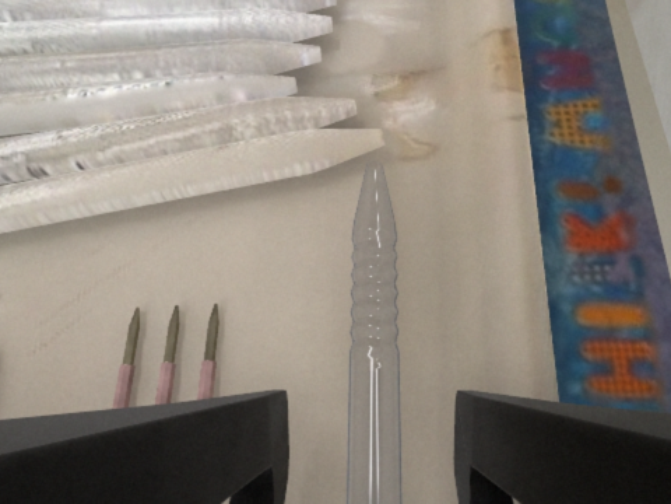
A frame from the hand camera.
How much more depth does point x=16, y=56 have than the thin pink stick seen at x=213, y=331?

23 mm.

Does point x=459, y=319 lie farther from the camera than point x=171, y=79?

No.

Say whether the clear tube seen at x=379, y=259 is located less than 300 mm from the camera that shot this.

Yes.

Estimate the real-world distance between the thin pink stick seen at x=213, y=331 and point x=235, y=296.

9 mm.

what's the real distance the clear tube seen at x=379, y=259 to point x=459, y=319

20 mm.

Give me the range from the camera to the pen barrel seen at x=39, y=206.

122 mm.

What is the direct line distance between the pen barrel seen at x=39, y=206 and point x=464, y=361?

93 mm.

